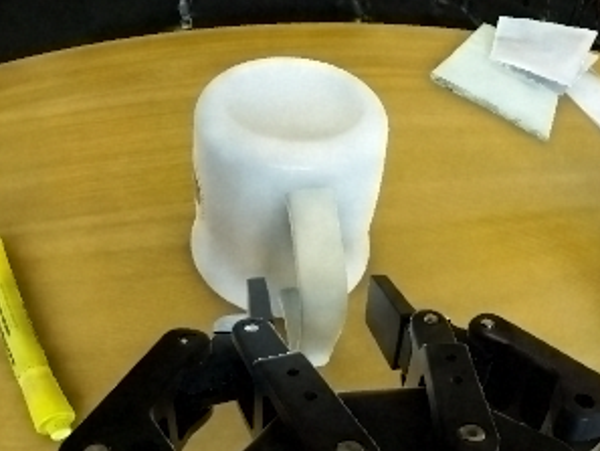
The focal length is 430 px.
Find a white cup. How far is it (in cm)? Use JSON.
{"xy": [304, 227], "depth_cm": 14.2}
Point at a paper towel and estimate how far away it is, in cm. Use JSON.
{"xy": [534, 43], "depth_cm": 34.2}
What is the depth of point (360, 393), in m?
0.093
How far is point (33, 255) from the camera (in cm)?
22.6
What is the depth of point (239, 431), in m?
0.169
